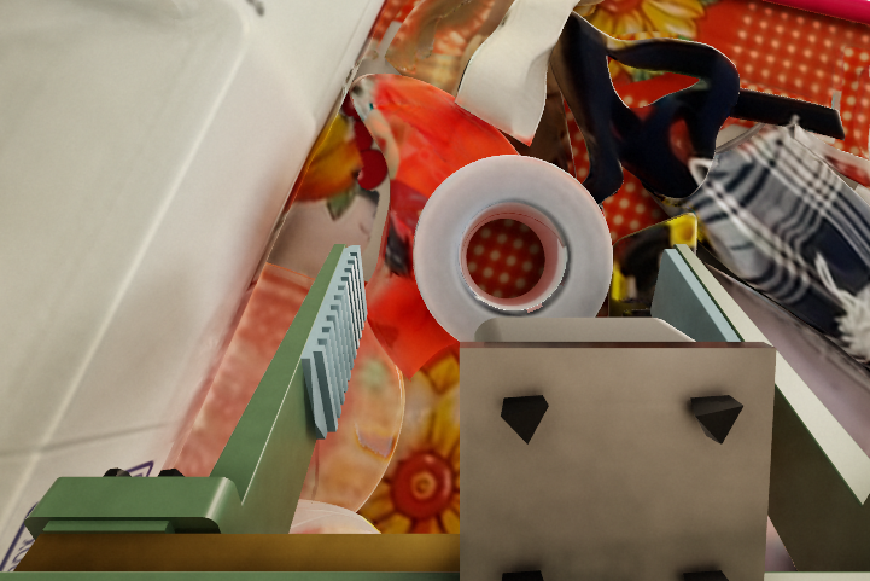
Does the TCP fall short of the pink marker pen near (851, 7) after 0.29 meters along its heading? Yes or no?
no

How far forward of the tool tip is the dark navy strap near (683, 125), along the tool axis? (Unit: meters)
0.086 meters

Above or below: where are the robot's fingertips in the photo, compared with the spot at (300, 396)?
above

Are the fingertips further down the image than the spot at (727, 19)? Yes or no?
yes

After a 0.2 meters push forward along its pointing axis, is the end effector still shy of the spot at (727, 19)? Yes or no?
no

